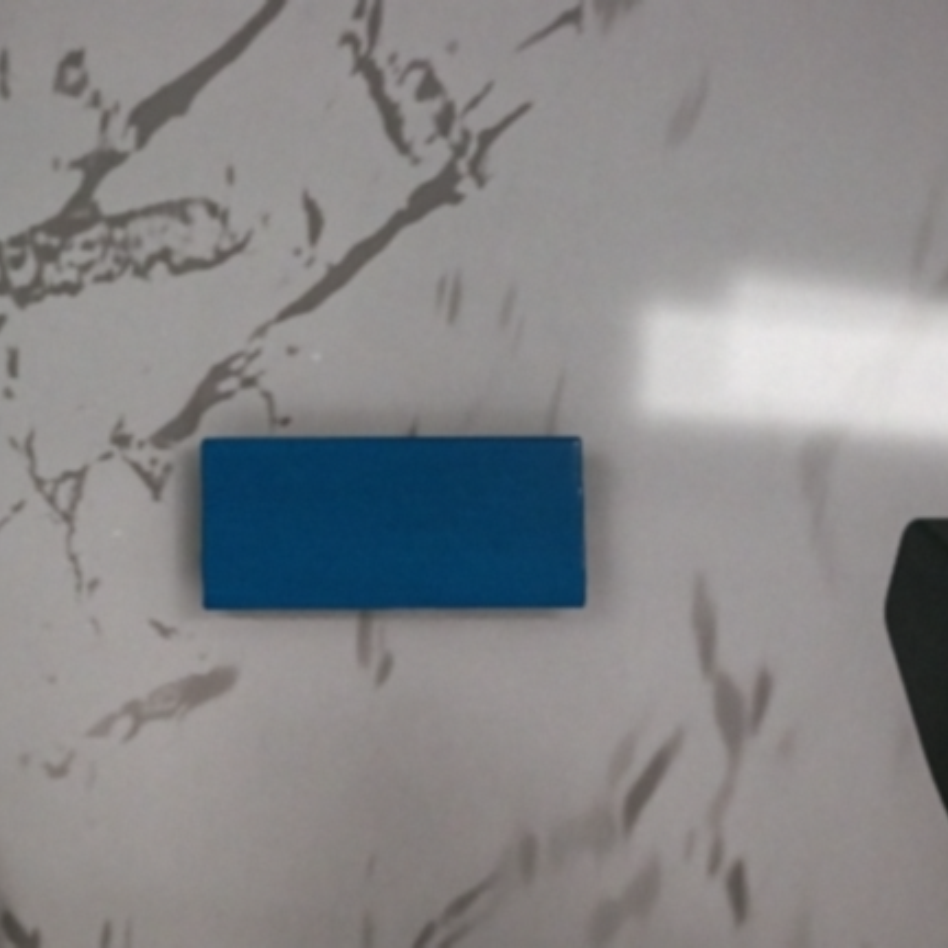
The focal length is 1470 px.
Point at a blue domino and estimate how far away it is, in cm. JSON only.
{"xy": [260, 512], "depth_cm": 16.7}
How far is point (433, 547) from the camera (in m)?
0.167
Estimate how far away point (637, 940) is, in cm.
16.9
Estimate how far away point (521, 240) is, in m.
0.176
